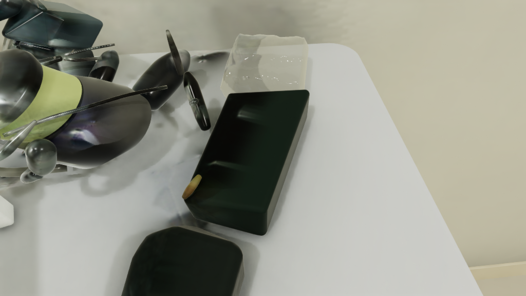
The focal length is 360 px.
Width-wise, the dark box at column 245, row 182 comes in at 6 cm.
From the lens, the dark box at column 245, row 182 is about 23 cm away.
